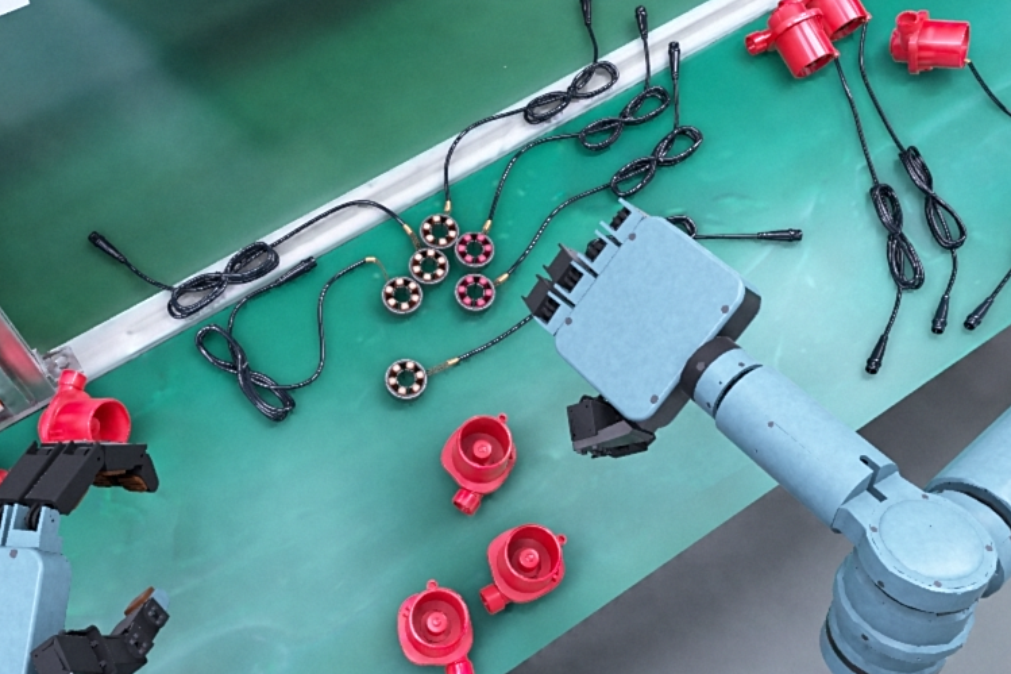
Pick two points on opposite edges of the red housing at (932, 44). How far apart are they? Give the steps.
True size ≈ 7.7 cm
Endpoints: (891, 37), (967, 51)
Size in pixels = √((967 - 891)² + (51 - 37)²) = 77 px
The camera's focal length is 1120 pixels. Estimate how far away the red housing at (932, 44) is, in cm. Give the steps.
Distance = focal length · true size / size in pixels = 1120 · 7.7 / 77 = 112.0 cm
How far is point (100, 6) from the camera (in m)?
1.14
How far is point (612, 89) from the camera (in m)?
1.11
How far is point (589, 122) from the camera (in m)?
1.09
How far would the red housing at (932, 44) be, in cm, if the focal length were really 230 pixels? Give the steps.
Distance = focal length · true size / size in pixels = 230 · 7.7 / 77 = 23.0 cm
